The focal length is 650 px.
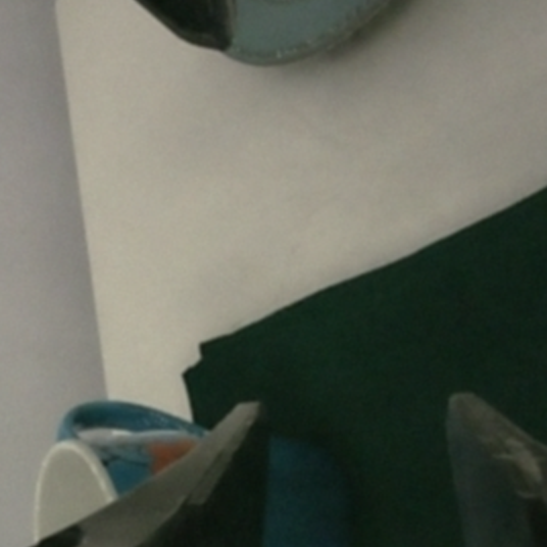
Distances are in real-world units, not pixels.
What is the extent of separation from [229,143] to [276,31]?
0.075m

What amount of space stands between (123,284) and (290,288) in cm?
17.6

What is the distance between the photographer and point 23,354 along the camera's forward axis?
0.472 meters

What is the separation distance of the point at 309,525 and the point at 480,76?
16.6 centimetres

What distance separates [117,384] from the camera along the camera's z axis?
447 millimetres

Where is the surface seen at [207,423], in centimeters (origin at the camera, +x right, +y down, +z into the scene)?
(-3.4, 7.8, 33.5)

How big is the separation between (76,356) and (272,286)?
0.781 feet

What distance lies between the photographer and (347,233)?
0.272m

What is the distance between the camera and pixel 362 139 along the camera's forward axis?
268mm

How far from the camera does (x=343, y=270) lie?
27.3 cm

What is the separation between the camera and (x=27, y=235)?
503mm

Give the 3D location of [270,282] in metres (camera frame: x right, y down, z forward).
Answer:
(-0.001, 0.005, 0.313)

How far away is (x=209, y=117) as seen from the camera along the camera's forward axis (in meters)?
0.362

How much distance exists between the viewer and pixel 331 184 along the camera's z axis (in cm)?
28.2

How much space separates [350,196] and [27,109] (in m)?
0.353

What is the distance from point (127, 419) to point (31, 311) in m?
0.227

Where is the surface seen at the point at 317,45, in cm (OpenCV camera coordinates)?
(1.7, -8.3, 25.7)

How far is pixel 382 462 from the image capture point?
0.241 m
